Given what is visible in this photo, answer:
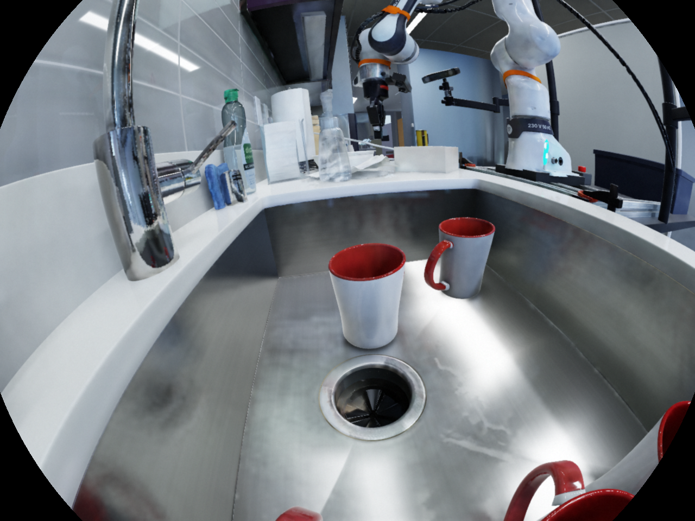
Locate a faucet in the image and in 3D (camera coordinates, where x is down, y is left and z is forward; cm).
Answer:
[122,101], at (-11.7, 16.5, 11.0)

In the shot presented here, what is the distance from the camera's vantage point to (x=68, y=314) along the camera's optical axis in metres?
0.102

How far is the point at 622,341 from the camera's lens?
0.509 feet

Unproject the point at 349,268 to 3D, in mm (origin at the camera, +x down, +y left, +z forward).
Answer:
(11, -3, 335)

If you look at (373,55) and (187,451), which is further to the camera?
(373,55)

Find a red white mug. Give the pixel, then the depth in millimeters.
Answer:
[459,264], 352 millimeters

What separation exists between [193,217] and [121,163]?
22.2 centimetres

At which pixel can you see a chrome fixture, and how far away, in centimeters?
[190,169], 21.2 centimeters

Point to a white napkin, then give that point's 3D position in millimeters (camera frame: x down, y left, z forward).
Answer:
(378, 160), at (-203, -64, 492)

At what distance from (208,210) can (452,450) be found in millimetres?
464

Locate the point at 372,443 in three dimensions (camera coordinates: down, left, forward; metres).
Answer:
(0.171, -0.023, 0.197)

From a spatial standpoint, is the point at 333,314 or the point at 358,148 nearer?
the point at 333,314

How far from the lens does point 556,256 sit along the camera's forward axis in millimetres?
272

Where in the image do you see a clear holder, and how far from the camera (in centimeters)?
[283,135], 55.4 centimeters

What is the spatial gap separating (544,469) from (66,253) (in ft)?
1.131

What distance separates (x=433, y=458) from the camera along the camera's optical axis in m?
0.172

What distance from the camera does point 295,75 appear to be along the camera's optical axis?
134.4 centimetres

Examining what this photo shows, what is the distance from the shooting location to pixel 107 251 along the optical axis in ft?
0.509

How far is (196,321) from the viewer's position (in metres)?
0.171

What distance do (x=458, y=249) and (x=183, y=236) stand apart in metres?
0.355

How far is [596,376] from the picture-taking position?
0.181m

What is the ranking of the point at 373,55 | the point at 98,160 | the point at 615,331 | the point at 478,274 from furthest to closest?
the point at 373,55 > the point at 478,274 > the point at 615,331 > the point at 98,160
